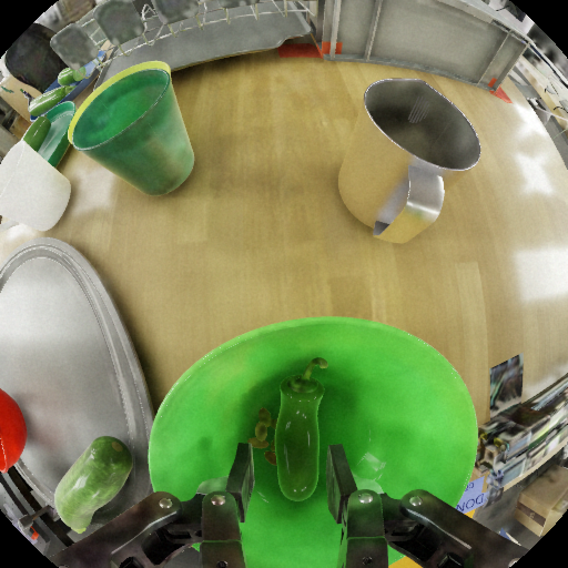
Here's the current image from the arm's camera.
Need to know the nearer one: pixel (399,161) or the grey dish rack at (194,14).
Between pixel (399,161) and the grey dish rack at (194,14), the one more in the foreground is pixel (399,161).
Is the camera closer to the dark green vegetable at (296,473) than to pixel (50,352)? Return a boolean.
true
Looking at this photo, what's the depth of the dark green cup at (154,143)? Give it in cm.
The distance between the lens and the dark green cup at (154,143) is 12.1cm.
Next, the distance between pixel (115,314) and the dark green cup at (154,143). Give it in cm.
Straight-line distance, pixel (115,314) to the dark green cup at (154,143): 12.1cm.
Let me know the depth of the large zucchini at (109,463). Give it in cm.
Looking through the camera, the large zucchini at (109,463) is about 11.0cm away.
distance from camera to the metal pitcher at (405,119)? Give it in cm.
Seen from the camera, the metal pitcher at (405,119) lies at a depth of 12.8cm.
